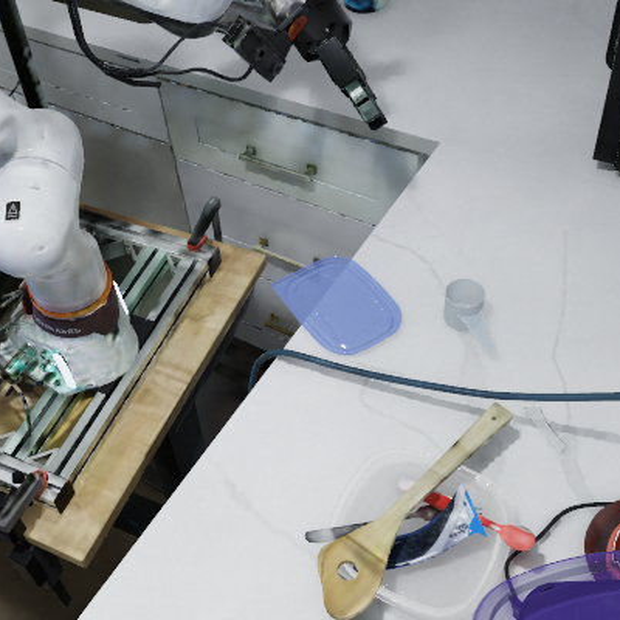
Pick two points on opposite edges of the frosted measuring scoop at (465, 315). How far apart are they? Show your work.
True size ~ 4.5 cm
Endpoints: (444, 320), (481, 313)
Size in pixels = sqrt((481 - 444)**2 + (320 - 313)**2) = 38 px
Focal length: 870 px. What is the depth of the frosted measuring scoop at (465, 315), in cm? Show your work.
Depth = focal length * true size / size in pixels = 870 * 4.5 / 38 = 103.0 cm
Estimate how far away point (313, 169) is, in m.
1.538
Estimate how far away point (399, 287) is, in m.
1.140
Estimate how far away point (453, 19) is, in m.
1.515
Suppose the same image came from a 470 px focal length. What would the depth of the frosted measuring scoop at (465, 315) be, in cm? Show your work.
Depth = focal length * true size / size in pixels = 470 * 4.5 / 38 = 55.7 cm
